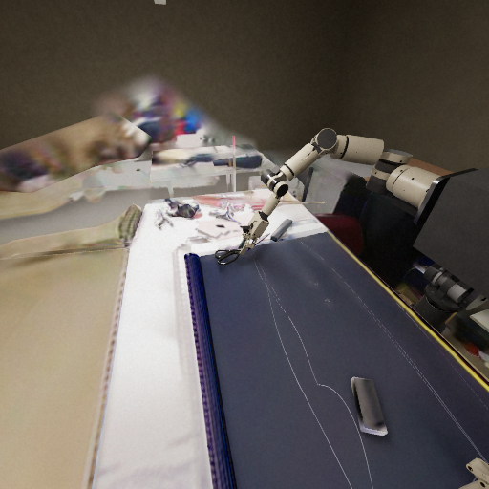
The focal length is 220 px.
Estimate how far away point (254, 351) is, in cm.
67.3
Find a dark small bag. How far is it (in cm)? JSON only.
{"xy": [181, 212], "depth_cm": 130.1}
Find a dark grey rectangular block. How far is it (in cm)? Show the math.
Location: (363, 396)
Opposite edges: (356, 409), (379, 403)
Apparent span = √((379 - 356)² + (409 - 403)²) = 24 px
Physical span ≈ 6.0 cm
Distance from the camera = focal length × physical span / apparent span = 220 × 6.0 / 24 = 55.0 cm
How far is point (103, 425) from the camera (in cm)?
54.6
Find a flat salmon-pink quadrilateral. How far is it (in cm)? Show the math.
Location: (223, 203)
Opposite edges: (196, 202), (227, 204)
Apparent span = √((227 - 196)² + (204 - 202)²) = 31 px
Physical span ≈ 20.6 cm
Distance from the camera = focal length × physical span / apparent span = 220 × 20.6 / 31 = 146.2 cm
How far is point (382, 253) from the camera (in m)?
1.818
